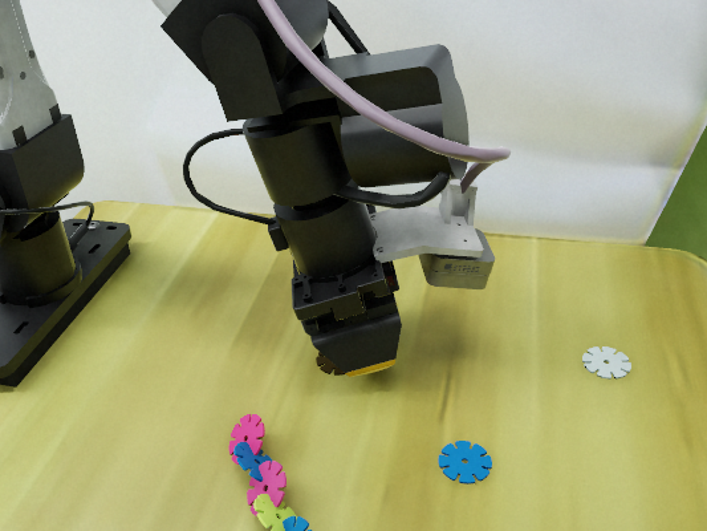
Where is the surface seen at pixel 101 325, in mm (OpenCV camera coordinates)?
(-205, 49, 585)

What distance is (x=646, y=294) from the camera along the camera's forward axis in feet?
1.956

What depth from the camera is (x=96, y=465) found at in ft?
1.531

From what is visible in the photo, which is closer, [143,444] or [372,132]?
[372,132]

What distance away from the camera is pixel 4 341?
53.0 centimetres

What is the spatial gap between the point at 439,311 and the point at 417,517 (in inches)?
7.69

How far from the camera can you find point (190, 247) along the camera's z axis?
0.676 metres

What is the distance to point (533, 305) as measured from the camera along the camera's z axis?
0.588 metres

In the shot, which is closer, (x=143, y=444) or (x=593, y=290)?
(x=143, y=444)

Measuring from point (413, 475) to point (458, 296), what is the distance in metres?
0.188

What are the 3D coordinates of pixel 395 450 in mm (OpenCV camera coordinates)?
(27, 119, 470)

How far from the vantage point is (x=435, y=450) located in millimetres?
469

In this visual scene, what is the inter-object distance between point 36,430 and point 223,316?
16.5cm

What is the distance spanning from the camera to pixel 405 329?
22.39 inches

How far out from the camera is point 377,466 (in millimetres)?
460

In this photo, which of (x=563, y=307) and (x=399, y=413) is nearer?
(x=399, y=413)

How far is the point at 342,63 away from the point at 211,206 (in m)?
0.121
